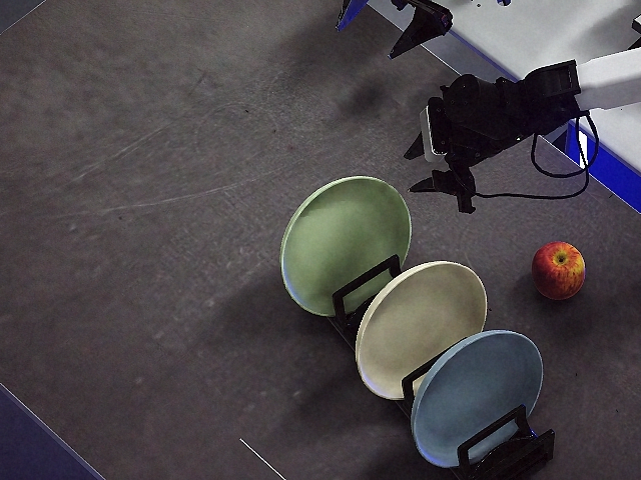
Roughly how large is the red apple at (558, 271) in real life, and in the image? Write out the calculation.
True size ≈ 7.6 cm
Edge pixels: (558, 242), (558, 299)
Apparent size = 299 - 242 = 57 px
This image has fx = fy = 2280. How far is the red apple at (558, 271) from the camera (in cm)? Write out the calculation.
Distance = focal length * true size / apparent size = 2280 * 7.6 / 57 = 304.0 cm
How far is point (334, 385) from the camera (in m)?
2.952
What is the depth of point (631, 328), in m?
2.982
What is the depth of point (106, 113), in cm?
318.1
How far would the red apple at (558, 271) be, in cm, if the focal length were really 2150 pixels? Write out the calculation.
Distance = focal length * true size / apparent size = 2150 * 7.6 / 57 = 286.7 cm
